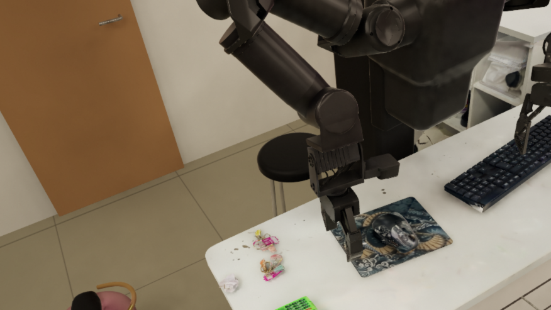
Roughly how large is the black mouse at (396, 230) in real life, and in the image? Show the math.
Actual size: about 11.0 cm
Edges: (381, 216), (414, 248)
Size in the image = sqrt((414 - 381)^2 + (248 - 216)^2) = 46 px
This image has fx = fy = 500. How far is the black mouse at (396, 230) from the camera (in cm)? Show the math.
Distance = focal length * actual size / size in the image = 500 * 11.0 / 46 = 119.6 cm
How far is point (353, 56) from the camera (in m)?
1.018
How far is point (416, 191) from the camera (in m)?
1.274
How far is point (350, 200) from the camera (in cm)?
97.1
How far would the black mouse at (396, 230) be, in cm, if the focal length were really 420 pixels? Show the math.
Distance = focal length * actual size / size in the image = 420 * 11.0 / 46 = 100.4 cm
